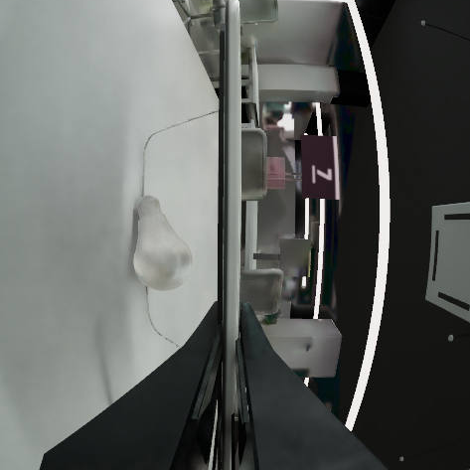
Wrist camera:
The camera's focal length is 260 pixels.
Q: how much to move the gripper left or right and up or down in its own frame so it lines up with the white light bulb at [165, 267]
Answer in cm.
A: 6.6 to the left, then 7.4 down
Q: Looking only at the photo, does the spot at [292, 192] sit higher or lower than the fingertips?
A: higher
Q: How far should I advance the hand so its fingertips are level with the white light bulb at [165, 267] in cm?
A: 13.1
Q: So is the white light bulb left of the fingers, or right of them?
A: left
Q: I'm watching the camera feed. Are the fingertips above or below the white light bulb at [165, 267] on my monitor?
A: below
